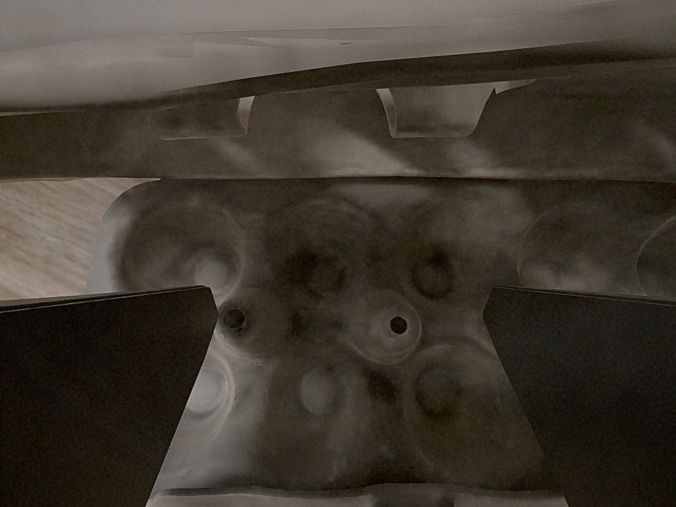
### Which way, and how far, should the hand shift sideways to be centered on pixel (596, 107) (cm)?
right by 8.1 cm

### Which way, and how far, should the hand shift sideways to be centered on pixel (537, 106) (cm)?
right by 6.1 cm

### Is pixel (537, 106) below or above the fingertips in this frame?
above

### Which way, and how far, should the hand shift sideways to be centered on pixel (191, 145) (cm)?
left by 5.3 cm

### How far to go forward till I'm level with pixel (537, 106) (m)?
0.053 m

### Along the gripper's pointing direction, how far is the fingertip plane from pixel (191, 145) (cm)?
4.9 cm

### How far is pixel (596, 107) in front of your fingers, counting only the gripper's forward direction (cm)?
5.4 cm

